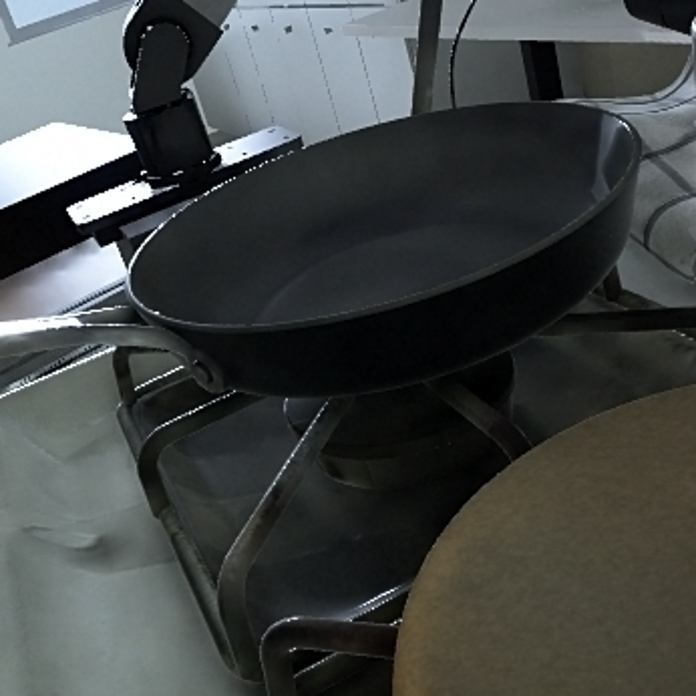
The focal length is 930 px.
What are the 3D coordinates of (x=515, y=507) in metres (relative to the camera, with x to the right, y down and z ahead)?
(0.043, 0.041, 0.241)

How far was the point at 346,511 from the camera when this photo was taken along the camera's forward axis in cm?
35.2

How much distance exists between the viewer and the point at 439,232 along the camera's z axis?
430mm

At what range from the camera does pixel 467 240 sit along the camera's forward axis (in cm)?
41.4

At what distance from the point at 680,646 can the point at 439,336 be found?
12.3 cm

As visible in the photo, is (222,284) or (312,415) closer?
(312,415)

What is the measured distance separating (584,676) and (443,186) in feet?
0.982

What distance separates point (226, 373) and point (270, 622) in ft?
0.273

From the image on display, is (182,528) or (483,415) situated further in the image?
(182,528)

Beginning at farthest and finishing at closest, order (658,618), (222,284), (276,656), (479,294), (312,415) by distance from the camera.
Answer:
1. (222,284)
2. (312,415)
3. (479,294)
4. (276,656)
5. (658,618)

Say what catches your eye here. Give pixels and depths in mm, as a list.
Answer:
- grate [232,628]: 264 mm
- dark grey frying pan [230,288]: 423 mm

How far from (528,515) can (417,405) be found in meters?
0.125

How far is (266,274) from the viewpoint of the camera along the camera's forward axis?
43.4cm

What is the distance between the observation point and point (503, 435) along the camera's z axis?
287 millimetres

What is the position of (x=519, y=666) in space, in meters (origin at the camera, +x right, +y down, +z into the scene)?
(0.036, 0.067, 0.197)

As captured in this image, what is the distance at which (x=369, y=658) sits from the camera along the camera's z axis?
266 millimetres

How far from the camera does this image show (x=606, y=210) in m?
0.301

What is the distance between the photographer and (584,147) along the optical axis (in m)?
0.394
